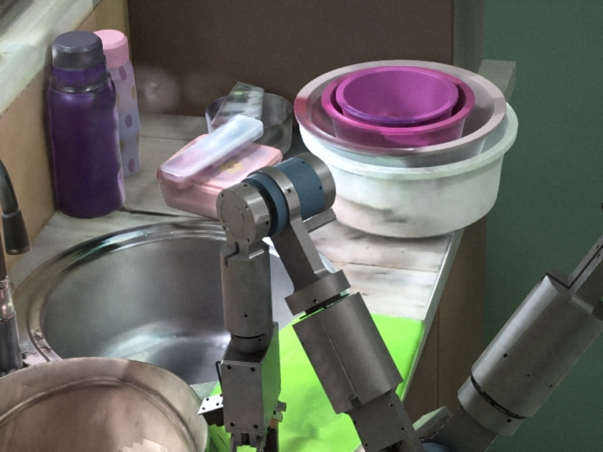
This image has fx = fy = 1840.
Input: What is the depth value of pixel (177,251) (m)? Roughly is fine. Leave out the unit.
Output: 2.6
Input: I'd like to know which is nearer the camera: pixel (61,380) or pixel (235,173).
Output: pixel (61,380)
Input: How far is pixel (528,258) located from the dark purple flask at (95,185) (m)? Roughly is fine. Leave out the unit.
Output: 0.9
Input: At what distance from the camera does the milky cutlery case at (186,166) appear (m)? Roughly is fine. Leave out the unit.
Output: 2.6
